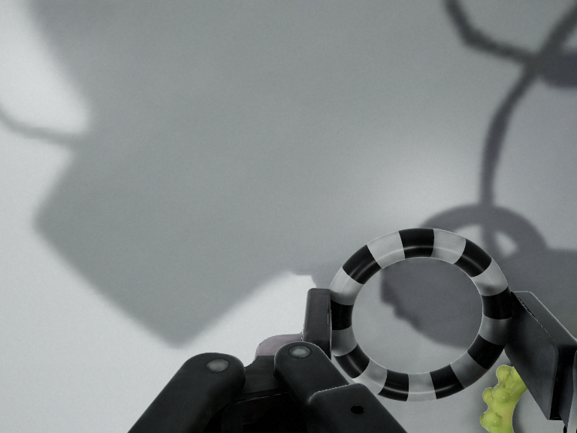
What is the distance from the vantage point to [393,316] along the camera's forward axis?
20.6 centimetres

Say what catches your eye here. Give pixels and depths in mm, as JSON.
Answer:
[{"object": "small striped ring", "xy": [490, 278], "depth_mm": 152}]

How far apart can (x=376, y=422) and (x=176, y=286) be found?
5.37 inches

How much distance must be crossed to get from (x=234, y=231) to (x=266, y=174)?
0.086 feet

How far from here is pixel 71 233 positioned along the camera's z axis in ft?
0.685

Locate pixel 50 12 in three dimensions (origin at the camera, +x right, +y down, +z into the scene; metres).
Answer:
(-0.083, -0.072, 0.187)

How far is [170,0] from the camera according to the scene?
0.182 metres

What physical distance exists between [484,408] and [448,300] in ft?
0.175

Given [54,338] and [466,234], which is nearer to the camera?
[466,234]

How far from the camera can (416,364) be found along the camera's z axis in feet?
0.692

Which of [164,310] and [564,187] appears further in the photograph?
[164,310]

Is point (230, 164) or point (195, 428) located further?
point (230, 164)

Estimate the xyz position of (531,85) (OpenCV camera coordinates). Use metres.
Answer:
(0.087, -0.047, 0.178)

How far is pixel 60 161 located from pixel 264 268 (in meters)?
0.087

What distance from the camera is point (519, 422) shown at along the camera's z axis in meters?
0.214

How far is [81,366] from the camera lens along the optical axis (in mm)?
225

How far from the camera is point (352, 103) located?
18.5 cm

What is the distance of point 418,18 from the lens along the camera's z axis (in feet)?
0.576
